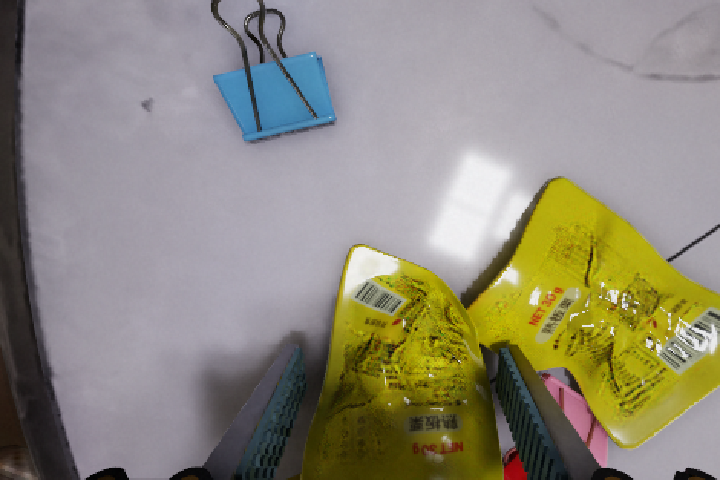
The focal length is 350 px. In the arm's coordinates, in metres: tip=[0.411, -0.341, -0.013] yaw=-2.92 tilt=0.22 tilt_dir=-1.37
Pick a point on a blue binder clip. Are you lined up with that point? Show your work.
Blue binder clip: at (302, 103)
Where the gripper would land: (401, 346)
Error right in the image ≈ -0.041 m
Error up in the image ≈ 0.109 m
Image right, in the arm's axes = (cos(yaw), sin(yaw)) = (cos(-2.92), sin(-2.92)) = (-0.976, -0.220)
Image up, in the arm's axes = (-sin(yaw), cos(yaw)) = (0.220, -0.976)
Move = error right · image right + error up · image up = -0.041 · (-0.976, -0.220) + 0.109 · (0.220, -0.976) = (0.064, -0.097) m
Target = tip + move = (0.411, -0.341) + (0.064, -0.097) = (0.475, -0.438) m
Distance to move = √(0.064² + (-0.097)²) = 0.116 m
Lined up (within 0.02 m)? 0.116 ≥ 0.02, so no
